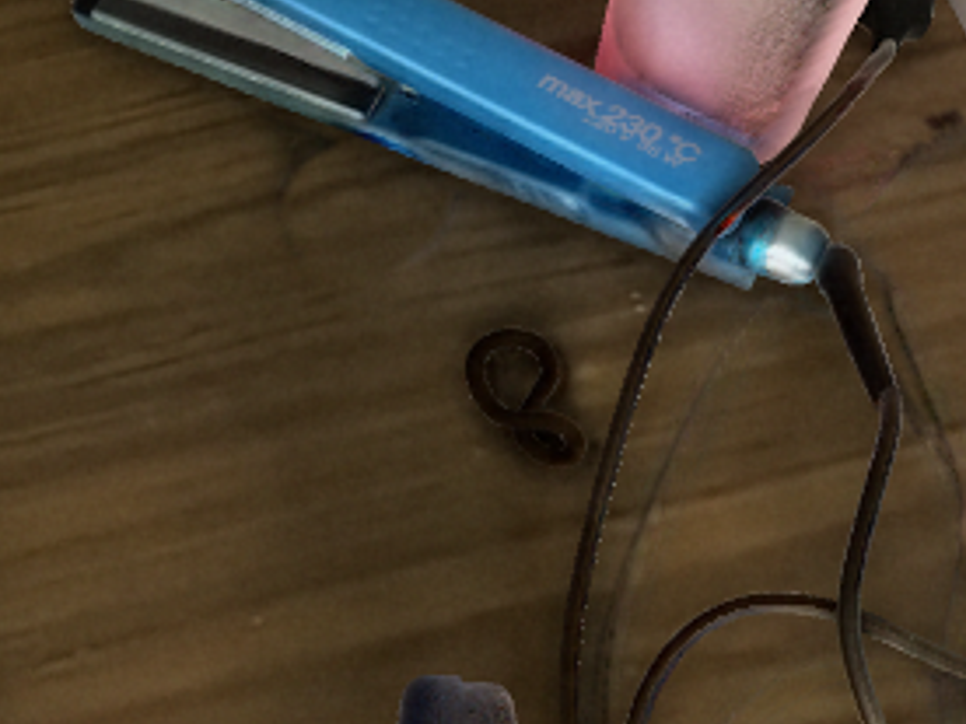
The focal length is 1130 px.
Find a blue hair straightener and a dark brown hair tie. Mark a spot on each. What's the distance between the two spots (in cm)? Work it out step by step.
Blue hair straightener: pixel (334, 8), depth ~ 34.0 cm
Dark brown hair tie: pixel (572, 431), depth ~ 33.8 cm
Offset in the image plane ~ 14.6 cm
Depth offset = 34.0 - 33.8 = 0.2 cm
Distance = sqrt(offset in the image plane**2 + depth offset**2) = sqrt(14.6**2 + 0.2**2) = 14.6 cm
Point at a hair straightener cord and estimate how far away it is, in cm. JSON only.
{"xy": [904, 8], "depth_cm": 38.5}
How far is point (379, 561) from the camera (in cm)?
33.3
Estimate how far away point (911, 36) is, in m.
0.390
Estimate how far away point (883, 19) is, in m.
0.384
